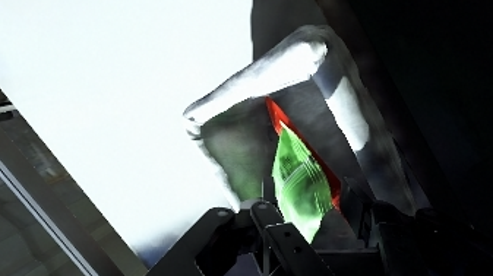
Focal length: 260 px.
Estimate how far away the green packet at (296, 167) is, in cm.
20.1
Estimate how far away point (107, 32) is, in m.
0.343
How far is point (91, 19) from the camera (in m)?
0.345
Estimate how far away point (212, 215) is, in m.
0.115
